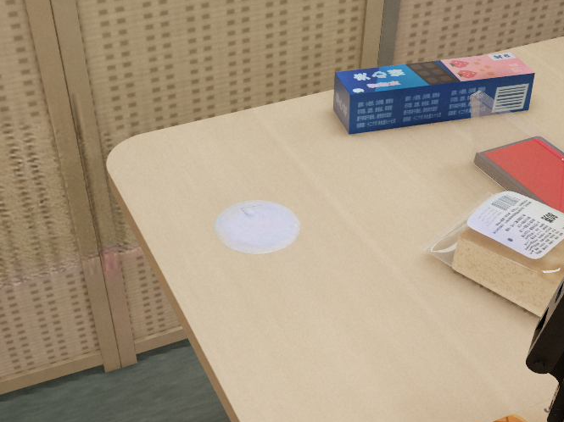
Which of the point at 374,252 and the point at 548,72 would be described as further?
the point at 548,72

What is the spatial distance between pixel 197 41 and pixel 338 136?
43.4 centimetres

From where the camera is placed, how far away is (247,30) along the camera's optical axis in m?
1.193

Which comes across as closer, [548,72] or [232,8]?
[548,72]

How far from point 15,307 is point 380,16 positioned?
792mm

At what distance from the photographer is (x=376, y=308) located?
61.2cm

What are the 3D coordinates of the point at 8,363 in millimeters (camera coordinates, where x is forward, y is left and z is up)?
(1368, 504, -280)

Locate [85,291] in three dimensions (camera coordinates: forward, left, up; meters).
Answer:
(1.347, 0.353, -0.145)

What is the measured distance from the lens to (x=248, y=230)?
2.245ft

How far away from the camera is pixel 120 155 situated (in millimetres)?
782

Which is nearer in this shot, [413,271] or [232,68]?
[413,271]

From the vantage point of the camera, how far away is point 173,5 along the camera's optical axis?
1.115 m

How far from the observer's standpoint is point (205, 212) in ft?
2.325

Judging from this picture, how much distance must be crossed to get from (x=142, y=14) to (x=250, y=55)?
194mm

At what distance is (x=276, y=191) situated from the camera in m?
0.736

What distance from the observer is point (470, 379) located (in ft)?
1.825

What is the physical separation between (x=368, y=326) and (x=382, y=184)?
0.194 metres
